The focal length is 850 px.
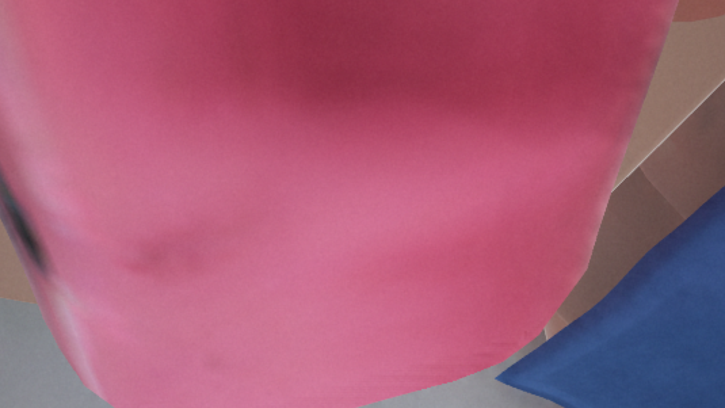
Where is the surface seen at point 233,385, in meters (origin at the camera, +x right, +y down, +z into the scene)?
(-0.013, 0.019, 0.089)

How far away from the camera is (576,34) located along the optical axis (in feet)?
0.24

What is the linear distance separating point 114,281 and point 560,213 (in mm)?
45

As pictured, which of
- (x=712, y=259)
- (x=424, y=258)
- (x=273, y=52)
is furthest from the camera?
(x=712, y=259)

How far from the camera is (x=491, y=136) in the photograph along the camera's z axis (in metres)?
0.08

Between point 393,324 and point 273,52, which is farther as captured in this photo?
point 393,324

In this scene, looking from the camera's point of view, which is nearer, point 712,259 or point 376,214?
point 376,214

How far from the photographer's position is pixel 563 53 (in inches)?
2.85

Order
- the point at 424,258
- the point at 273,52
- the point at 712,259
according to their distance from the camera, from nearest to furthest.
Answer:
the point at 273,52
the point at 424,258
the point at 712,259

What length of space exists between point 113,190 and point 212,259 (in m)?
0.01

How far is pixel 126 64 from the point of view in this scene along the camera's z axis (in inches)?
2.49

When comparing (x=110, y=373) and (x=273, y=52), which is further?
(x=110, y=373)

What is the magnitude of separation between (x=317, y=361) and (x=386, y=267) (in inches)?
0.53

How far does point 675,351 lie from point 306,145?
0.528ft

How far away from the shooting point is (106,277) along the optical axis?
8.0 cm

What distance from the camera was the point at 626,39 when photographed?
76mm

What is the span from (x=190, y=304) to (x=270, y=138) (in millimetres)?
21

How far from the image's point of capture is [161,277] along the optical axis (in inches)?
3.11

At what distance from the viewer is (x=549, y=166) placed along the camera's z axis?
0.08 metres

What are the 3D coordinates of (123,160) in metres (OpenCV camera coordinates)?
(-0.019, -0.004, 0.069)

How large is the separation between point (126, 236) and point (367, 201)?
0.02 metres

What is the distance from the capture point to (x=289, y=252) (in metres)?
0.08

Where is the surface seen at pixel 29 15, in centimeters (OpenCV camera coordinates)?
(-2.4, -1.4, 6.2)
